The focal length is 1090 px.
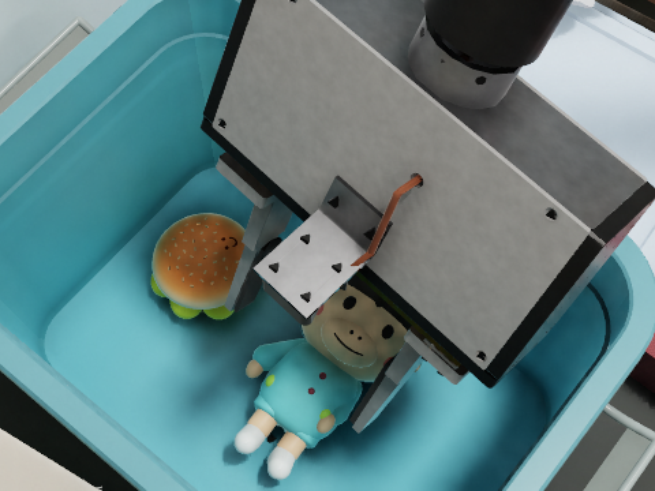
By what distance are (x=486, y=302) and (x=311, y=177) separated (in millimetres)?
80

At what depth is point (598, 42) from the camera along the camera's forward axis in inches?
24.80

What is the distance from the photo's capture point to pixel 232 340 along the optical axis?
0.571 meters

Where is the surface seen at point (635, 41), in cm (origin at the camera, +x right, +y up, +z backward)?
(17.8, 11.8, -62.7)

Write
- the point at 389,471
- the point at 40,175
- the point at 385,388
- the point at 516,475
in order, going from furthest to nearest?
1. the point at 389,471
2. the point at 40,175
3. the point at 385,388
4. the point at 516,475

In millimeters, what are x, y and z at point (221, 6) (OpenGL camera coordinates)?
(-49, 110, -504)

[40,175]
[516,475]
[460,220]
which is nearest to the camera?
[460,220]

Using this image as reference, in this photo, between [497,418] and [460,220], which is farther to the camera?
[497,418]

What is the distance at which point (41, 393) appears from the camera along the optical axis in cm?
41.5

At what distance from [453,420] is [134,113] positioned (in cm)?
21.9

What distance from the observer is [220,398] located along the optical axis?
1.829 ft

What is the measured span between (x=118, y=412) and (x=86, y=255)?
84 millimetres

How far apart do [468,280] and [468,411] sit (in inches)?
7.53

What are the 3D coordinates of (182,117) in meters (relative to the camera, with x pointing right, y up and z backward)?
(-0.075, 0.066, -0.569)

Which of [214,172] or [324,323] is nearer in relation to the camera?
[324,323]

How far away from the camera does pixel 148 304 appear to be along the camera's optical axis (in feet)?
1.907

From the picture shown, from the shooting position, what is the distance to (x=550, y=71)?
0.622 meters

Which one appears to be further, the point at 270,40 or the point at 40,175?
the point at 40,175

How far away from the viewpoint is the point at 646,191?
36.0 centimetres

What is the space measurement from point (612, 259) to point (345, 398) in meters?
0.155

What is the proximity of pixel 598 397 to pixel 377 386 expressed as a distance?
0.093m

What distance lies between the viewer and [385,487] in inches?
21.08

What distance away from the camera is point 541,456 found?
39.9 cm
